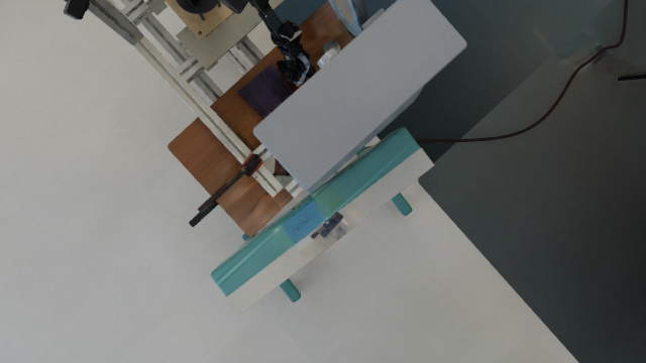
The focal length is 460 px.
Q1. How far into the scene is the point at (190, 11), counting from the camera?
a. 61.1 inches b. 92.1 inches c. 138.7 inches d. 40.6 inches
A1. d

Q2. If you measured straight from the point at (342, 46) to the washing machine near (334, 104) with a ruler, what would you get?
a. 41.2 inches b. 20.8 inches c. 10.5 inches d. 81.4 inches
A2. b

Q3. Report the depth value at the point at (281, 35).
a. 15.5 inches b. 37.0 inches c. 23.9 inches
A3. b

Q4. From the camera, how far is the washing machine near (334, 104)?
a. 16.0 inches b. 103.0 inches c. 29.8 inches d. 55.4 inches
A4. c

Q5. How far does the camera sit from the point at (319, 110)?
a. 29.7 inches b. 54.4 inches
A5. a

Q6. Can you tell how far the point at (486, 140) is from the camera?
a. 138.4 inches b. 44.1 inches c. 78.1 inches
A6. c

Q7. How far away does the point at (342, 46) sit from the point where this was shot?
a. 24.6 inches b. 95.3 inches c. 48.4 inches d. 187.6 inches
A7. c

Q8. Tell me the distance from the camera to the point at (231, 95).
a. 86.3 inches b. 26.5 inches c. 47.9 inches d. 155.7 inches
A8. c

